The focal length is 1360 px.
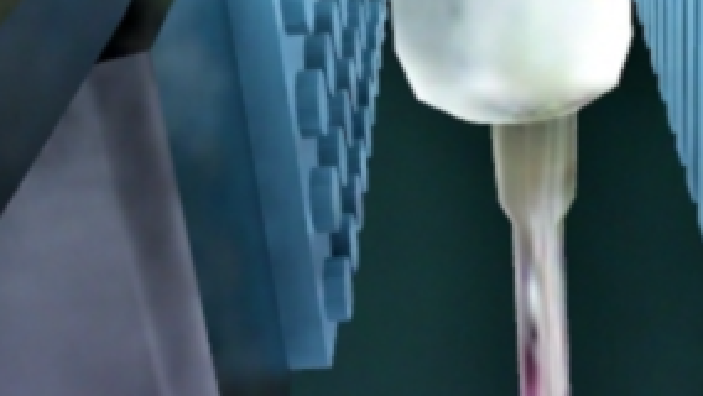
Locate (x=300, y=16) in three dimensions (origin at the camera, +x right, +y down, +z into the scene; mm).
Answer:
(-2, -8, 59)

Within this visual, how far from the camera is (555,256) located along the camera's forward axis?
0.376 ft

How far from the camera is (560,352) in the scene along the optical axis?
0.383 ft

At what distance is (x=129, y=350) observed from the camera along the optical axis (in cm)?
5.0

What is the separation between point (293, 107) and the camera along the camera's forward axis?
0.061 meters

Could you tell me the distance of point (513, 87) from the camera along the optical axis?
0.344ft

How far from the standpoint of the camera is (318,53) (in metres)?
0.065

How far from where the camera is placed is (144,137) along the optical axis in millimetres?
46

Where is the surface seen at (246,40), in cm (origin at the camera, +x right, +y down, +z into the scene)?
(-0.4, -0.7, 5.9)

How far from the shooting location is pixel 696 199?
0.077m

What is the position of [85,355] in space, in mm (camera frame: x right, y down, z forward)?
(-9, 6, 50)

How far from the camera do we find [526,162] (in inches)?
4.37
